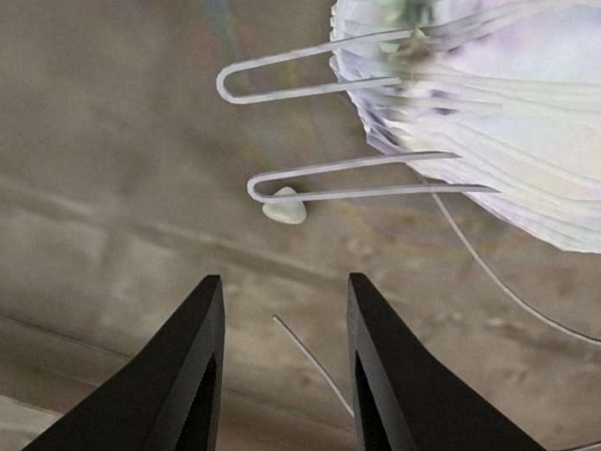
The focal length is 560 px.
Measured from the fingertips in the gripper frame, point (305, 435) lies 6 millimetres right, 76 millimetres down and 19 millimetres forward.
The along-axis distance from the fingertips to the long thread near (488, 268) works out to 23 millimetres.
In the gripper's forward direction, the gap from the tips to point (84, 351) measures 21 millimetres.
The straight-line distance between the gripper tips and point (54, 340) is 77 millimetres.
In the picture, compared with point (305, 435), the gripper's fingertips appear higher.
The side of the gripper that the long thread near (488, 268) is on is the right.
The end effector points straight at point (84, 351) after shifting 56 millimetres left and 41 millimetres down.
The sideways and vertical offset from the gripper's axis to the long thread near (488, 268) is 52 millimetres right and 13 millimetres down.
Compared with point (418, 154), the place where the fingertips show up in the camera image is lower.
